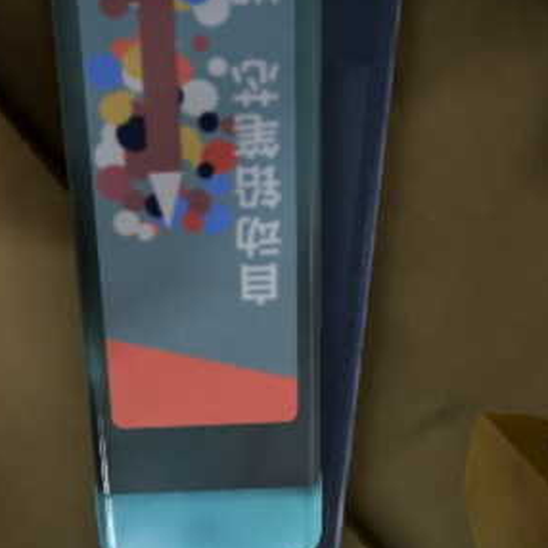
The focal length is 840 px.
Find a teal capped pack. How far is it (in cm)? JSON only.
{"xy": [188, 359], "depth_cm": 10.8}
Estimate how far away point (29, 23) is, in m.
0.11
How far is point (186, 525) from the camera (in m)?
0.12
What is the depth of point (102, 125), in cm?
9.8
